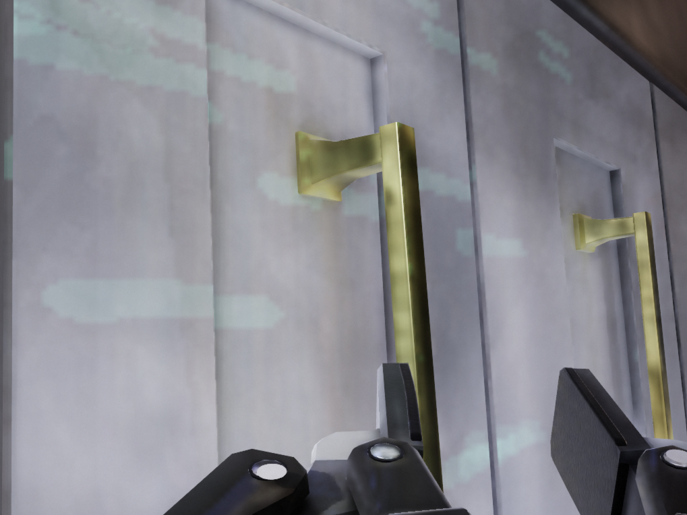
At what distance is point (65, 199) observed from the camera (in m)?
0.167

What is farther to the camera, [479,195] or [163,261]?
[479,195]

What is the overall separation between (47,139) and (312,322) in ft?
0.325

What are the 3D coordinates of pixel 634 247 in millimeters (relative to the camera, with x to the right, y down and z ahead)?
(180, -6, 472)

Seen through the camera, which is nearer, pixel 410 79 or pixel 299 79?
pixel 299 79

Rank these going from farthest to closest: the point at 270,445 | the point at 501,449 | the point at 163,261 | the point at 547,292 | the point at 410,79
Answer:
the point at 547,292, the point at 501,449, the point at 410,79, the point at 270,445, the point at 163,261

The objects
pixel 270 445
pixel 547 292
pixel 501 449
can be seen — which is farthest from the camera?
pixel 547 292

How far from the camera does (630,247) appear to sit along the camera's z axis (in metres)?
0.465

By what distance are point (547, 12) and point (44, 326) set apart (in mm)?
331

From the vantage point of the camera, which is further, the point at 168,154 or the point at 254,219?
the point at 254,219

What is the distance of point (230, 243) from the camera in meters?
0.213

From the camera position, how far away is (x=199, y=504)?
106 mm

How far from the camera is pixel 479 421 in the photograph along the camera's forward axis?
0.294 m

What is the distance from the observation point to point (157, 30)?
0.193 m

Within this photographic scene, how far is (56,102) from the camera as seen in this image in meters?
0.168

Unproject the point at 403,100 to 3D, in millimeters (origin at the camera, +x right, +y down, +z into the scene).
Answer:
(22, -57, 280)

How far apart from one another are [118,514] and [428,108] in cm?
18.7

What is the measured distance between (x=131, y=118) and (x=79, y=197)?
0.082 ft

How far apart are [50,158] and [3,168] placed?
10 millimetres

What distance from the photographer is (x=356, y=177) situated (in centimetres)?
24.0

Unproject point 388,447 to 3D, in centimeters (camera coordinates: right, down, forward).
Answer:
(0.7, 3.0, 12.1)

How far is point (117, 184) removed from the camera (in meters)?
0.178

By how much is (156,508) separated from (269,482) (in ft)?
0.247
